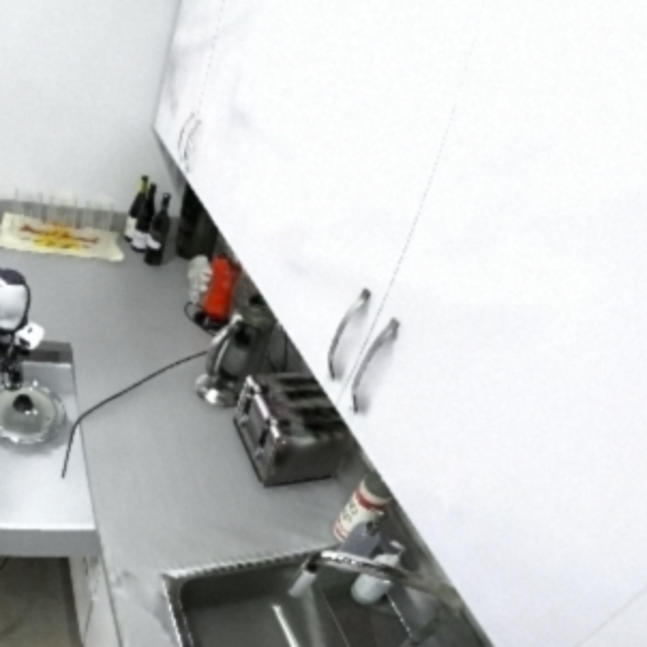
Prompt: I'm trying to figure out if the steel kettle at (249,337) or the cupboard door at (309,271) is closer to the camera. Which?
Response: The cupboard door

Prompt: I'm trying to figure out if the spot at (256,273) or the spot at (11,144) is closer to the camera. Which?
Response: The spot at (256,273)

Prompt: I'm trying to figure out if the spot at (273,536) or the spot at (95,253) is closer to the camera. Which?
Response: The spot at (273,536)

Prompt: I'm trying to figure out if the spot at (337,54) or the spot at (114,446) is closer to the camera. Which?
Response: The spot at (337,54)

